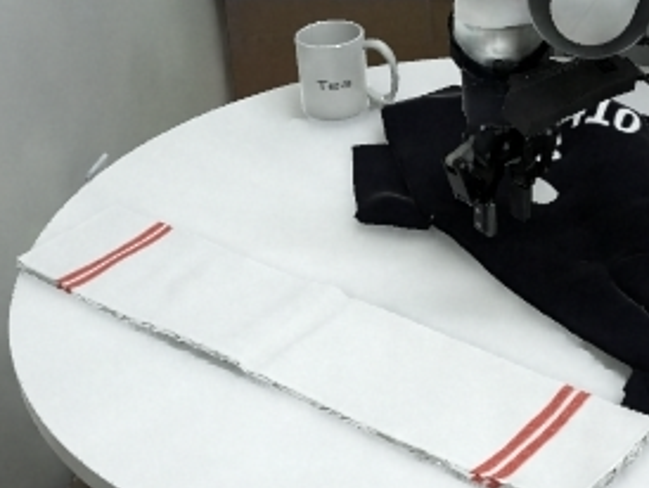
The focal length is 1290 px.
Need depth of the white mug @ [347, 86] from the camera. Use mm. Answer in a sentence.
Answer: The distance from the camera to the white mug @ [347, 86] is 1536 mm.
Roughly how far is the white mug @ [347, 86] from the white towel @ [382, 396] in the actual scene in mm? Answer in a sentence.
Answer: In the real scene, the white mug @ [347, 86] and the white towel @ [382, 396] are separated by 549 mm, point to point.
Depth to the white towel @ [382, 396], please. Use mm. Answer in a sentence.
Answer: The white towel @ [382, 396] is at a depth of 1087 mm.
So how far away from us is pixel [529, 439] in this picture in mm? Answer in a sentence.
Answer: The estimated depth of pixel [529, 439] from the camera is 1022 mm.
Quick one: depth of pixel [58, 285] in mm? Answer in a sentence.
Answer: In camera coordinates, pixel [58, 285] has a depth of 1292 mm.
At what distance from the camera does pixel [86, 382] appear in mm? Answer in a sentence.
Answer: Judging by eye, pixel [86, 382] is 1152 mm from the camera.
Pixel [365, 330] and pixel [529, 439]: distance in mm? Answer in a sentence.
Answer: Pixel [529, 439] lies at a distance from pixel [365, 330] of about 209 mm.
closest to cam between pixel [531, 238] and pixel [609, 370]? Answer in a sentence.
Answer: In the comparison between pixel [531, 238] and pixel [609, 370], the closer to the camera is pixel [609, 370].
